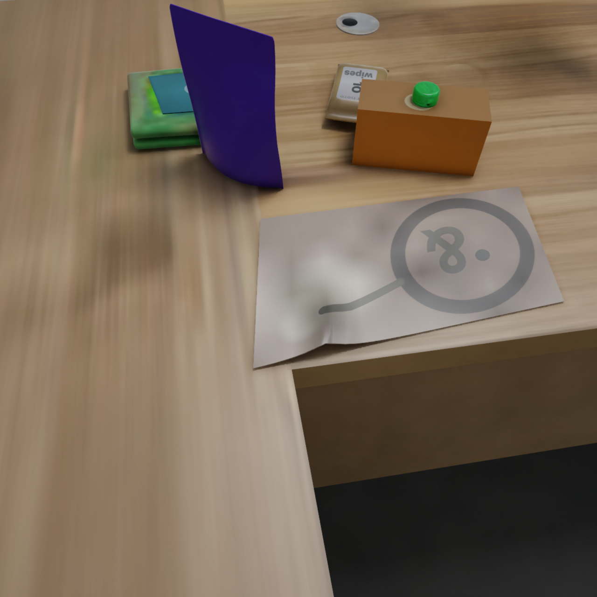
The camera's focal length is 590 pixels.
Question: what's the real distance the green packet at (147, 125) to the surface at (46, 568)
Answer: Around 48.5cm.

Question: How far would I have to move to get from the pale grey paper sheet at (318, 265) to the purple package at (243, 136) in a straight line?
Answer: About 16.2cm, straight-line.

Question: Between the surface at (544, 142) and the pale grey paper sheet at (318, 265), which is further from where the shot was taken?
Answer: My answer is the surface at (544, 142).

